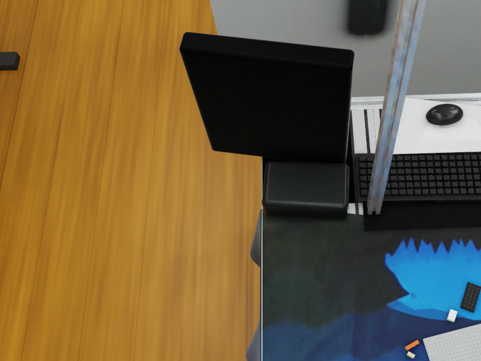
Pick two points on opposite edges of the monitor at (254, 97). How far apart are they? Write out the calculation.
Actual size ≈ 33.8 cm
Endpoints: (192, 91), (350, 108)
Apparent size = √((350 − 192)² + (108 − 91)²) = 159 px
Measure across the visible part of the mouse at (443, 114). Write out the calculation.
Actual size ≈ 9.4 cm
Endpoints: (425, 114), (463, 114)
Apparent size = 463 − 425 = 38 px
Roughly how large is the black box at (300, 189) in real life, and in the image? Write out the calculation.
Actual size ≈ 19.7 cm
Endpoints: (263, 188), (348, 192)
Apparent size = √((348 − 263)² + (192 − 188)²) = 85 px
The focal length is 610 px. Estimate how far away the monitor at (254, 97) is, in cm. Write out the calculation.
Distance from the camera = focal length × actual size / apparent size = 610 × 33.8 / 159 = 129.7 cm
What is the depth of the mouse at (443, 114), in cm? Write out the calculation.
Distance from the camera = focal length × actual size / apparent size = 610 × 9.4 / 38 = 150.9 cm
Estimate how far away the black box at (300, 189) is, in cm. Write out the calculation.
Distance from the camera = focal length × actual size / apparent size = 610 × 19.7 / 85 = 141.4 cm
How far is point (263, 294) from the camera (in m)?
1.380
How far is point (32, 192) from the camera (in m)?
2.320
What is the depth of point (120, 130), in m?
2.435
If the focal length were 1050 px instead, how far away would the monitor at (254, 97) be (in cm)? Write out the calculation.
Distance from the camera = focal length × actual size / apparent size = 1050 × 33.8 / 159 = 223.2 cm
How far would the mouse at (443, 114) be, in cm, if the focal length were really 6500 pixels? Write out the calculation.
Distance from the camera = focal length × actual size / apparent size = 6500 × 9.4 / 38 = 1607.9 cm
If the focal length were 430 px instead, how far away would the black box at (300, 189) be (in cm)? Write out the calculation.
Distance from the camera = focal length × actual size / apparent size = 430 × 19.7 / 85 = 99.7 cm
